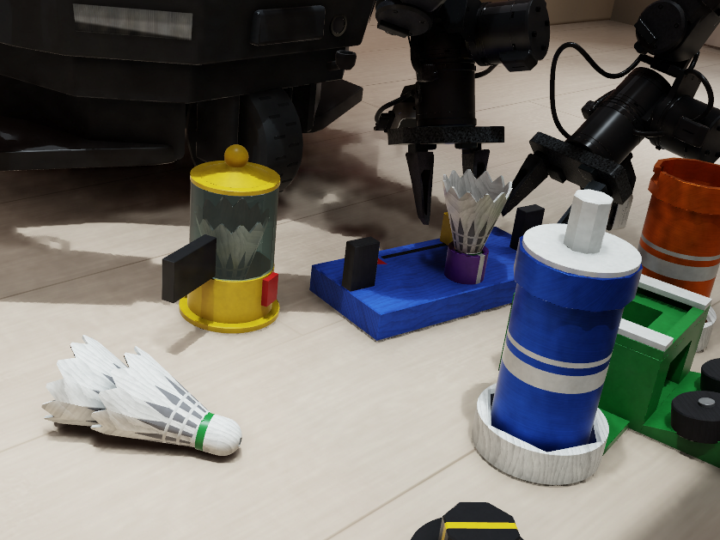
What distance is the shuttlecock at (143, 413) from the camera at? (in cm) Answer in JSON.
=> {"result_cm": 59.7}
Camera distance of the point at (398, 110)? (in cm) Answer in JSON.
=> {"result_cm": 95.6}
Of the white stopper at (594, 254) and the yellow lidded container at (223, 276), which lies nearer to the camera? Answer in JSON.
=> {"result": "white stopper"}
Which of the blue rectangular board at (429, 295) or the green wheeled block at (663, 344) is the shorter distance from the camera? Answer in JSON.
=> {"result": "green wheeled block"}
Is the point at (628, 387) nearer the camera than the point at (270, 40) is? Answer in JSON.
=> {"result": true}
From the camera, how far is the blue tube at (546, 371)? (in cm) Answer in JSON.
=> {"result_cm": 60.0}
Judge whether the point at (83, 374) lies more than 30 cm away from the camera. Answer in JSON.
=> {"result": true}
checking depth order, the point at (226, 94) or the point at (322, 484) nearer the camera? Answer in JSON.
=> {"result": "point at (322, 484)"}
